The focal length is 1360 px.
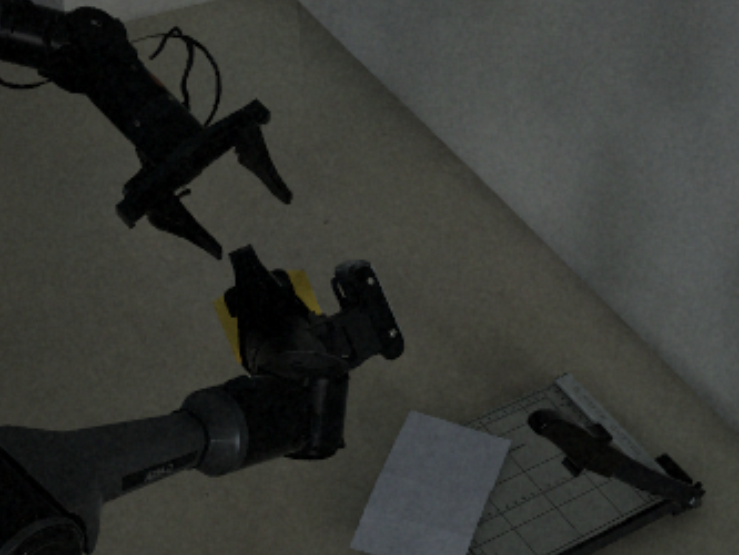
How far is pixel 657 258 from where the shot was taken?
1469 mm

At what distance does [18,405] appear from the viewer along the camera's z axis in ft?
4.60

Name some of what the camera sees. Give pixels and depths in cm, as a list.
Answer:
- white paper (449, 502): 128.4 cm

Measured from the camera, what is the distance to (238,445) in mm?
854

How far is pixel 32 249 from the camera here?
1583 millimetres

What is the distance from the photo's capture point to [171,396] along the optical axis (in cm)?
142.2

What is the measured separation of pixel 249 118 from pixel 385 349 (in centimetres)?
28.5

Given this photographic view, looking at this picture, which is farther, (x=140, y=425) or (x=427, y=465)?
(x=427, y=465)

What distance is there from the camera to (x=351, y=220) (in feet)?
5.41

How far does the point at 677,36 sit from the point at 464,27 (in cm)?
37.1

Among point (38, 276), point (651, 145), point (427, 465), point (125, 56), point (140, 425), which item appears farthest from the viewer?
point (38, 276)

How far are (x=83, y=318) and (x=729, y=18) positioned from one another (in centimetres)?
75.0

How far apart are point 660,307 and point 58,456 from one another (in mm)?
866

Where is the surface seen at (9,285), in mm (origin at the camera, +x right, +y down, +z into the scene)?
(-404, 9, 1537)

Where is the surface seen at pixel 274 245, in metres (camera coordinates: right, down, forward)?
(-0.113, -0.038, 1.609)

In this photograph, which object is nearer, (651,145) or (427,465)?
(427,465)

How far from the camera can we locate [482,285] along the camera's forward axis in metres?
1.57

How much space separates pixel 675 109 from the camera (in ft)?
4.60
